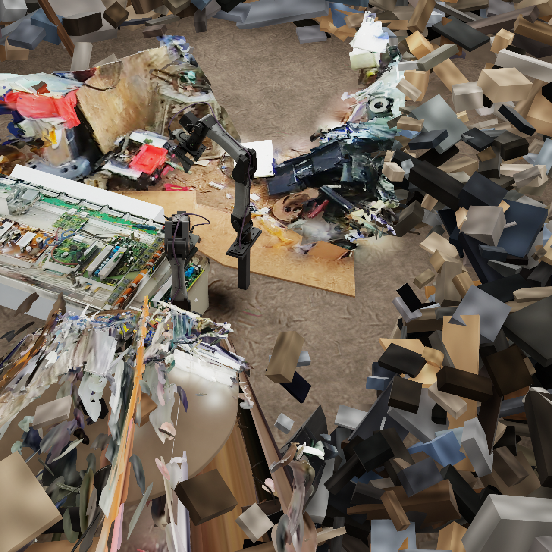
Q1. distance from camera to the spot at [39, 224] (centimeters)? No need to be exact. Spell it out.
A1. Three hundred ninety centimetres.

Q2. What distance is the spot at [111, 233] from the camera at (centimeters)? No need to be exact. Spell it out.
A2. Three hundred eighty-seven centimetres.

Q3. how far apart the spot at [200, 310] and the spot at [39, 224]
In centimeters, please. No need to be exact. Spell it out.
A3. Eighty-one centimetres.

Q4. Find the distance between the spot at [191, 119] and the spot at [281, 268]. In centimeters, please. No need to be exact. Spell it out.
A4. Eighty-nine centimetres.

Q5. What is the depth value of the spot at [200, 310] (centimeters)? No need to be exact. Spell it out.
A5. Three hundred eighty-nine centimetres.

